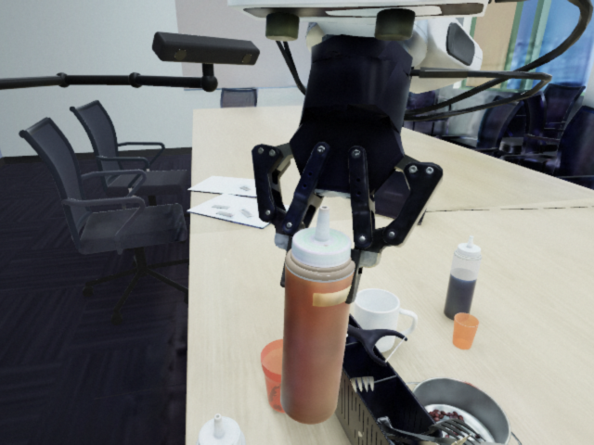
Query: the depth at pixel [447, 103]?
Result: 33.4 cm
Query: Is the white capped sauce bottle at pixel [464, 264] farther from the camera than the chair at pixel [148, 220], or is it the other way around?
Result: The chair
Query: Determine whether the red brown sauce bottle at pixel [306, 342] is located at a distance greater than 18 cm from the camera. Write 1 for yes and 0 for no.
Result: 1
